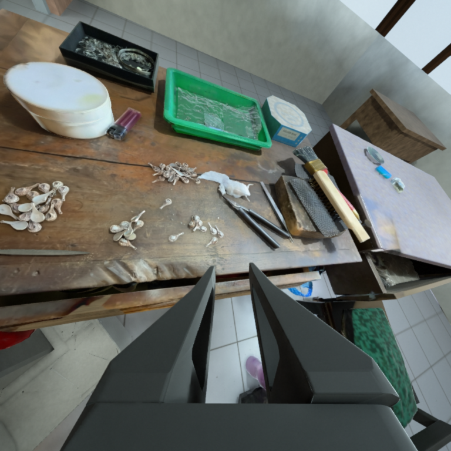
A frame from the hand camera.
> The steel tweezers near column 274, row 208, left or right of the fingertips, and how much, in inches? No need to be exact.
right by 4 inches
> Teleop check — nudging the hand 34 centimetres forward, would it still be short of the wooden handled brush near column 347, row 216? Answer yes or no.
no
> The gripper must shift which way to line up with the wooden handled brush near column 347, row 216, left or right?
right
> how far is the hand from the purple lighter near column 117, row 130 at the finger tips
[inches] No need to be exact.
12 inches
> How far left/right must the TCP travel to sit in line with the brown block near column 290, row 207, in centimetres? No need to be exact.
right by 12 centimetres
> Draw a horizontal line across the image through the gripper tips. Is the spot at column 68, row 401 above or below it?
below
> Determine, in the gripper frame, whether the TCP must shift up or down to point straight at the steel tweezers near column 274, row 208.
down
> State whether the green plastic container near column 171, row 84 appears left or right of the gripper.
left
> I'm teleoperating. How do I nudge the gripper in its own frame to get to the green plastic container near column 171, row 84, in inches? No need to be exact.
left by 5 inches / up by 8 inches / forward by 13 inches
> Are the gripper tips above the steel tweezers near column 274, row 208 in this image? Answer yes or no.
no
